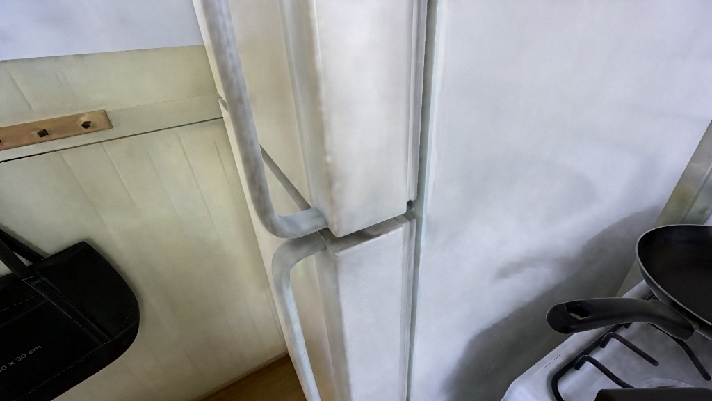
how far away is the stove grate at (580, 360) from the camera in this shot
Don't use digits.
Three hundred seventy-five millimetres
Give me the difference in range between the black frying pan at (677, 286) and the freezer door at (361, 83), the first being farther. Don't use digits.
Two hundred forty-five millimetres
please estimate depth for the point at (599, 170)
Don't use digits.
Four hundred sixteen millimetres
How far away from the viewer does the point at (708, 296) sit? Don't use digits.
Four hundred twenty-four millimetres
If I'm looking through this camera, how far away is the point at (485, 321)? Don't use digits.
Four hundred fifty-seven millimetres
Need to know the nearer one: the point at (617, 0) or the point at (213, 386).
The point at (617, 0)
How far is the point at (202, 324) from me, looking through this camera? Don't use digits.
One thousand one hundred nineteen millimetres
